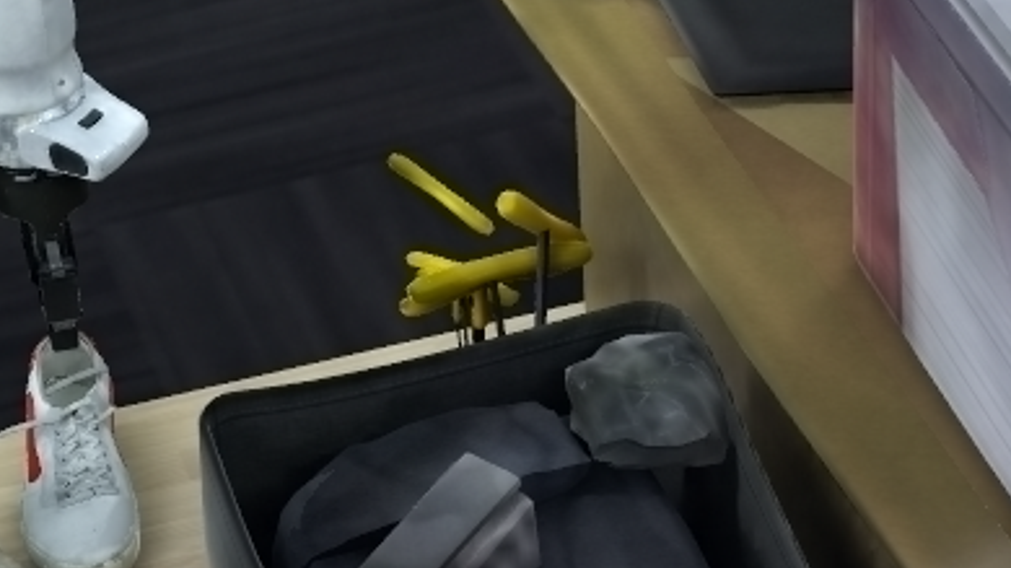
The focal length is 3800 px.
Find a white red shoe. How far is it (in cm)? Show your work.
Location: (66, 483)
Edge pixels: (26, 467), (118, 452)
Apparent size = sqrt((118 - 26)**2 + (467 - 452)**2) = 93 px
Physical size ~ 7.3 cm
Depth = focal length * physical size / apparent size = 3800 * 7.3 / 93 = 298.3 cm
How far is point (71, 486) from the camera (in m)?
2.779
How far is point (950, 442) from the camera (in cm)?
225.1
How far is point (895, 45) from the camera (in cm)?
222.9
